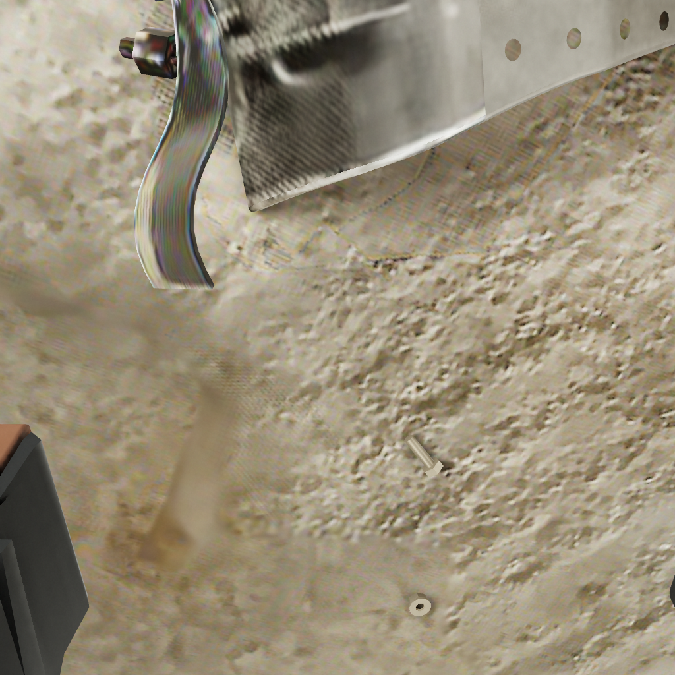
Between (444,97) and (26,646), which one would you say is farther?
(444,97)

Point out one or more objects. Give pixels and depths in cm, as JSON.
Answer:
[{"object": "beige-grey bolt", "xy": [424, 458], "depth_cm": 40.6}]

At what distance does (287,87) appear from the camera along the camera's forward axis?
28.6cm

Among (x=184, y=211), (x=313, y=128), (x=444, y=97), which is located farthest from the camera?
(x=313, y=128)

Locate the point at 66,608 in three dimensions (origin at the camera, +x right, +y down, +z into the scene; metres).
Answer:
(-0.031, 0.031, 0.081)

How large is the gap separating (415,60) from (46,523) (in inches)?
8.63

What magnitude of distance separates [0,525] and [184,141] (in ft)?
0.609

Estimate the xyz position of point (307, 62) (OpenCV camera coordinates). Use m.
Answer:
(-0.012, -0.106, 0.272)

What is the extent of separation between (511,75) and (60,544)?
24.7 centimetres

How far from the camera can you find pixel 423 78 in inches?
9.95

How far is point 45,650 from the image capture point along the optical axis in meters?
0.076

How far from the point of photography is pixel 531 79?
27.5 centimetres

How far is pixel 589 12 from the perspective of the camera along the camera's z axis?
27.9cm

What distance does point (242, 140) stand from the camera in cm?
32.5

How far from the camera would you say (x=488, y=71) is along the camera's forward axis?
0.866ft

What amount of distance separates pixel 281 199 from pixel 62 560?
0.256m

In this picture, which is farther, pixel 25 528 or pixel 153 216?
pixel 153 216

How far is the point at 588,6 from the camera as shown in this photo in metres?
0.278
